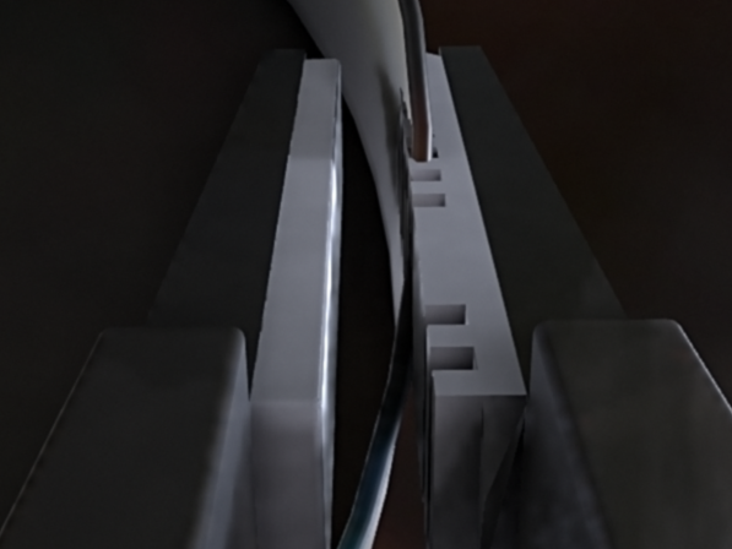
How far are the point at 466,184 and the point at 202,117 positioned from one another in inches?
2.53

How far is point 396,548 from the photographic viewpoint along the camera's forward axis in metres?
0.49

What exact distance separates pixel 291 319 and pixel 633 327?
0.02m

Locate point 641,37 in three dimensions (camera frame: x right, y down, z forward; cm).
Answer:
(14.2, -12.2, 56.6)

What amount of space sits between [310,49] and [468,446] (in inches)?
3.45

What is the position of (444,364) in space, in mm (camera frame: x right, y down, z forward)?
(4, 4, 51)

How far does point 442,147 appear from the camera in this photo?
0.07m

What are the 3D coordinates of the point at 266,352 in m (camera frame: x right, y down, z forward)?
(-0.005, 0.004, 0.050)

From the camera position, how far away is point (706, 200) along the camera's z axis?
0.54 metres

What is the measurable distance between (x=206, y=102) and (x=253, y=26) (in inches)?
0.44

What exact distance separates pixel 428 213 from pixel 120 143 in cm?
6.9

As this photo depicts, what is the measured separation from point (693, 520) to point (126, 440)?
0.060ft

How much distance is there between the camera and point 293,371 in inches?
1.92

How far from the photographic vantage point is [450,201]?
0.07 m

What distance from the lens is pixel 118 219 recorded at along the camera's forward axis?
121 millimetres

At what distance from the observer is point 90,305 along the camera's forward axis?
0.12 m

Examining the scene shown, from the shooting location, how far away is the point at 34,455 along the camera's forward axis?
4.45 inches

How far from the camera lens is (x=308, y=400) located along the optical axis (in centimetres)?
4.7
